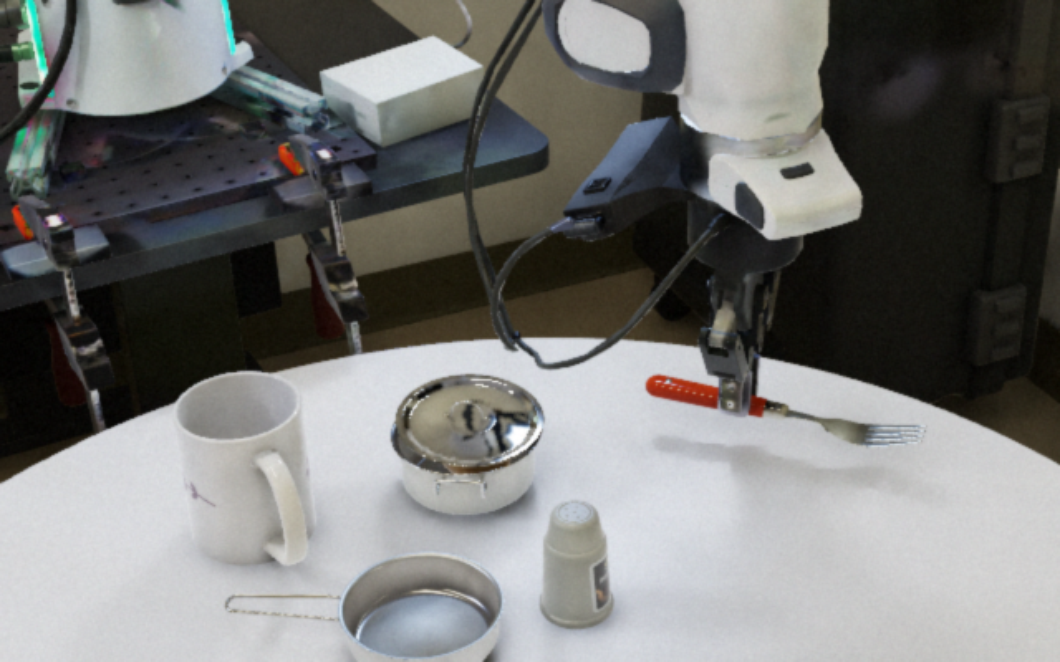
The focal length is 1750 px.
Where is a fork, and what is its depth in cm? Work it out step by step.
Location: (762, 407)
Edge pixels: (748, 411), (922, 441)
Apparent size = √((922 - 748)² + (441 - 411)²) = 177 px
True size ≈ 11.9 cm
Depth = focal length × true size / apparent size = 1750 × 11.9 / 177 = 117.7 cm
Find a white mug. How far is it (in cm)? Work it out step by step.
Location: (224, 495)
Edge pixels: (233, 372), (255, 564)
Apparent size = √((255 - 233)² + (564 - 372)²) = 193 px
True size ≈ 12.5 cm
Depth = focal length × true size / apparent size = 1750 × 12.5 / 193 = 113.3 cm
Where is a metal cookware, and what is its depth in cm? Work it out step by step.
Location: (436, 417)
Edge pixels: (396, 420), (544, 420)
Apparent size = 544 - 396 = 148 px
True size ≈ 9.9 cm
Depth = focal length × true size / apparent size = 1750 × 9.9 / 148 = 117.1 cm
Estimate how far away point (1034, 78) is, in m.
2.227
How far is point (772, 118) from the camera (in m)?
1.052
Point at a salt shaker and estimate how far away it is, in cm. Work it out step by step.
Location: (583, 585)
Edge pixels: (577, 499), (577, 628)
Apparent size = 628 - 499 = 129 px
True size ≈ 7.9 cm
Depth = focal length × true size / apparent size = 1750 × 7.9 / 129 = 107.2 cm
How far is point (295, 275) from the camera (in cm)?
271.5
